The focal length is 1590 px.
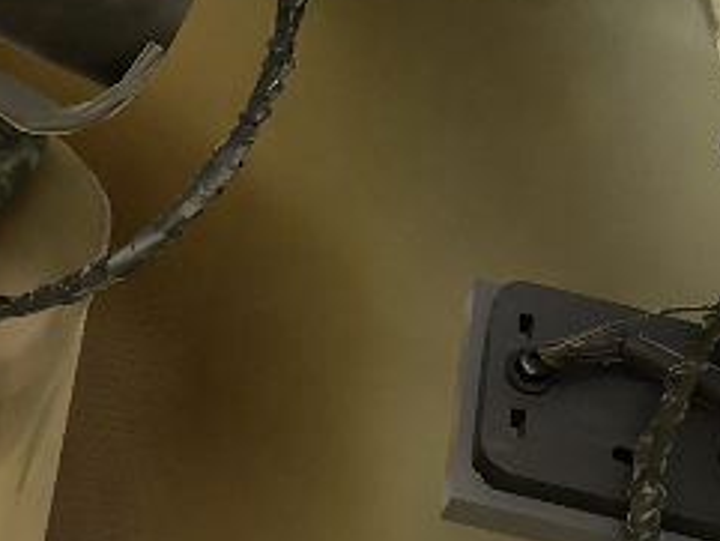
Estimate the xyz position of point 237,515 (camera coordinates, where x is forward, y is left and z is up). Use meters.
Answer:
(1.064, 0.083, -0.165)

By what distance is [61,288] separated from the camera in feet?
1.327

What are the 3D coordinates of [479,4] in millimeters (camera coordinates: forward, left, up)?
(702, -52, 117)

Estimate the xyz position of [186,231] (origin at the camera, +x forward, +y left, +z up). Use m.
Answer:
(0.884, 0.097, 0.022)

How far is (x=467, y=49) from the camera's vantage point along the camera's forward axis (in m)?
0.721

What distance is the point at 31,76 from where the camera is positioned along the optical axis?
2.775ft

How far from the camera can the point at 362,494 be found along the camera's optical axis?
990 mm

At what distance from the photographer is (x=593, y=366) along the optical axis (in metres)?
0.466

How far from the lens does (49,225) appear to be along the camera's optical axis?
64.3 centimetres

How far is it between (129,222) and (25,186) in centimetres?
24.6

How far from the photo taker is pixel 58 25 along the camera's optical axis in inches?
14.27

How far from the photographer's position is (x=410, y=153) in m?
0.778

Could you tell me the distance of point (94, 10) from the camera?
1.180 ft
